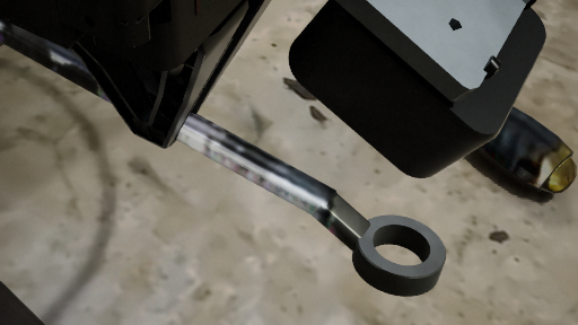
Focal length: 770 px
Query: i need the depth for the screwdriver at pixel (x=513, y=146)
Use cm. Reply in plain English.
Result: Measured from the camera, the screwdriver at pixel (x=513, y=146) is 44.0 cm away.
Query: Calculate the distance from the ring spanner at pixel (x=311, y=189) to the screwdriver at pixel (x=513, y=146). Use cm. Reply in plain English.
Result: The ring spanner at pixel (x=311, y=189) and the screwdriver at pixel (x=513, y=146) are 23.6 cm apart.
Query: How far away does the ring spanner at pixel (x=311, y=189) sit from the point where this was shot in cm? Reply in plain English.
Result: The depth of the ring spanner at pixel (x=311, y=189) is 23.9 cm.
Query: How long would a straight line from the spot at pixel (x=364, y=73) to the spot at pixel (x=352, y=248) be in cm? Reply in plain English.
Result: In the real scene, the spot at pixel (x=364, y=73) and the spot at pixel (x=352, y=248) are separated by 10.0 cm, point to point.
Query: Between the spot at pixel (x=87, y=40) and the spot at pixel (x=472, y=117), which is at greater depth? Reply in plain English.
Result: For the spot at pixel (x=87, y=40) versus the spot at pixel (x=472, y=117), the deeper object is the spot at pixel (x=87, y=40).
